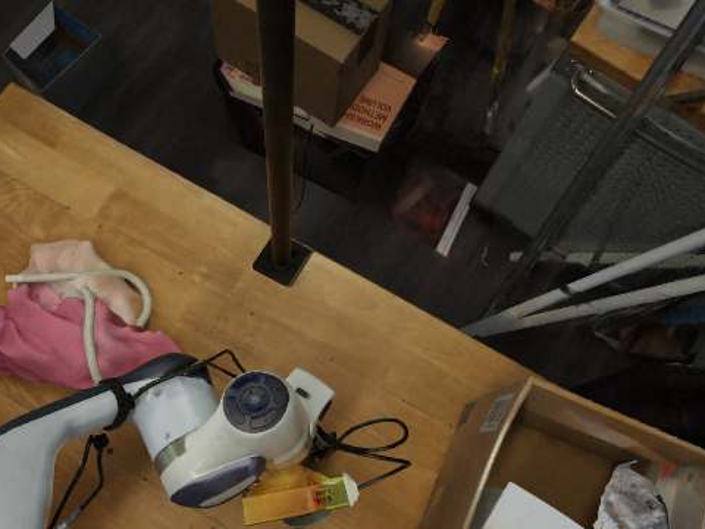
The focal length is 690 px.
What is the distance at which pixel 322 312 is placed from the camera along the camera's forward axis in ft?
3.828

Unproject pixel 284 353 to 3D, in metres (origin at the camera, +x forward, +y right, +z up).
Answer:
(1.142, -0.113, -0.147)

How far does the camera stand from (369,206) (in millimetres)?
2181

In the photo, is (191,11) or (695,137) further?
(191,11)

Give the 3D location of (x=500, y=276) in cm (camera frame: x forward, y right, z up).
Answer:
(214.8, 46.0, -3.9)

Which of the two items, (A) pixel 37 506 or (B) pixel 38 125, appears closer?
(A) pixel 37 506

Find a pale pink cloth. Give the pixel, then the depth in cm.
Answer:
(72, 256), 109.9 cm

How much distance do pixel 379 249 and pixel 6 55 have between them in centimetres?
123.0

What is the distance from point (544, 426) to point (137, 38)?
6.112 feet

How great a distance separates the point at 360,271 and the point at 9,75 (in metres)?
1.280

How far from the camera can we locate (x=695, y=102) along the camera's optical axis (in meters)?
1.249

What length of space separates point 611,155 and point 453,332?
1.545 feet

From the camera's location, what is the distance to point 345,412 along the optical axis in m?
1.123

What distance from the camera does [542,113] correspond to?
150.1cm

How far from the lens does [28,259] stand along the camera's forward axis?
45.37 inches

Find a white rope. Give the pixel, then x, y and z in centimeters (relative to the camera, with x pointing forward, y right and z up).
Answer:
(44,276), at (106.8, -47.3, -1.9)

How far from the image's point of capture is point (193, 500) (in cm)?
75.2

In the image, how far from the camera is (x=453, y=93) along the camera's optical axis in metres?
2.322
